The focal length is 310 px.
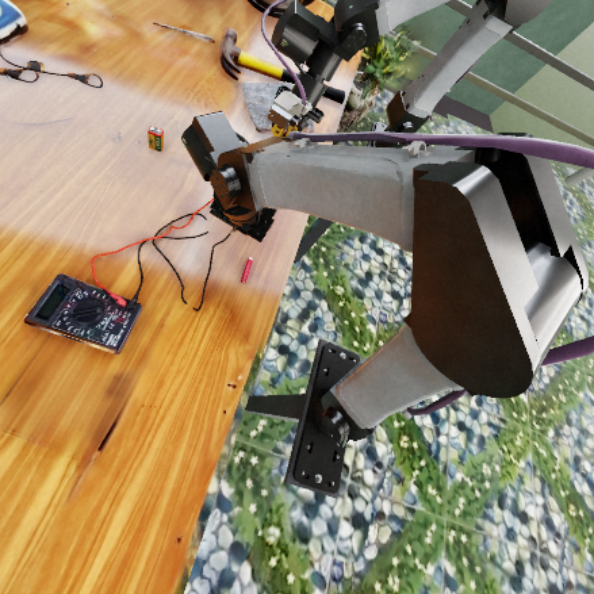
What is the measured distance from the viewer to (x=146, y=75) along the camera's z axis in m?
0.589

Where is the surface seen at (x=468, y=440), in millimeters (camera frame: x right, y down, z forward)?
(733, 576, 1441)

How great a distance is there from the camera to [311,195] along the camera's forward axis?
0.236m

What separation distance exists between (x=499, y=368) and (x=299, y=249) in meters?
1.127

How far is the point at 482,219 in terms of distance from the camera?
0.132 metres

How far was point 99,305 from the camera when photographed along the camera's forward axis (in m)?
0.440

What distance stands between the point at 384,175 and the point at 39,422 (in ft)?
1.633

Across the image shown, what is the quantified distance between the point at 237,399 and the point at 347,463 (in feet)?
2.940

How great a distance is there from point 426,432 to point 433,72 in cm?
131.3

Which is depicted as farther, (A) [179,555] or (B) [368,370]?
(A) [179,555]

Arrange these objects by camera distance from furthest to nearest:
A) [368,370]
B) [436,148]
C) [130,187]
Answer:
[130,187] → [368,370] → [436,148]

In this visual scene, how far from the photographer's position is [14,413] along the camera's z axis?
1.323ft

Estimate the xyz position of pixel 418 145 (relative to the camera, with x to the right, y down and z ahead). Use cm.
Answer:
(7.2, -9.1, 16.9)

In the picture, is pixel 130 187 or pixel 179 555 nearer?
pixel 179 555

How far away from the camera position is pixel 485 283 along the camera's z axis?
0.472 feet

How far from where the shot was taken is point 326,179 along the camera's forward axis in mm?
215

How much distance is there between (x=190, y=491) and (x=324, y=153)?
0.457m

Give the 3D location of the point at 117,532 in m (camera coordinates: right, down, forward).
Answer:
(-0.216, 0.272, 0.415)

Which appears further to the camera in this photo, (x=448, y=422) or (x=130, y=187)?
(x=448, y=422)

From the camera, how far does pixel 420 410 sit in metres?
0.301

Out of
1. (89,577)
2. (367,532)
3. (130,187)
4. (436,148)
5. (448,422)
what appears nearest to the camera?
(436,148)

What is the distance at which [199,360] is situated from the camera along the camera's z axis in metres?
0.493

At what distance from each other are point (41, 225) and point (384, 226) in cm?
53.3
